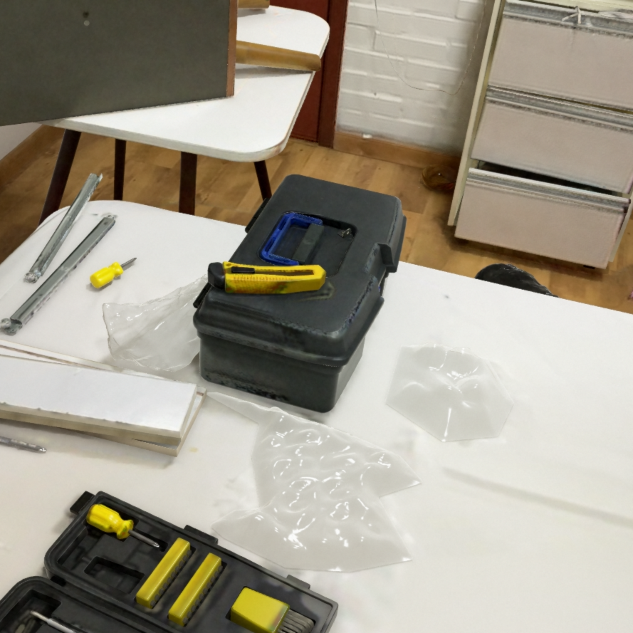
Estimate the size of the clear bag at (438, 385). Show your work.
True size ≈ 16.4 cm
Edge pixels: (395, 365), (506, 418)
Size in the image = sqrt((506 - 395)^2 + (418 - 365)^2) = 123 px
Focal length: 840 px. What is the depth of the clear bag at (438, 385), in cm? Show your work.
Distance from the camera = focal length * true size / size in the image = 840 * 16.4 / 123 = 112.0 cm
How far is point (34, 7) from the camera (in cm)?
131.6
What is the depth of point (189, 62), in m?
1.48
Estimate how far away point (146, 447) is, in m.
1.02
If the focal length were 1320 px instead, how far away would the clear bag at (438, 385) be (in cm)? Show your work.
Distance from the camera = focal length * true size / size in the image = 1320 * 16.4 / 123 = 176.0 cm
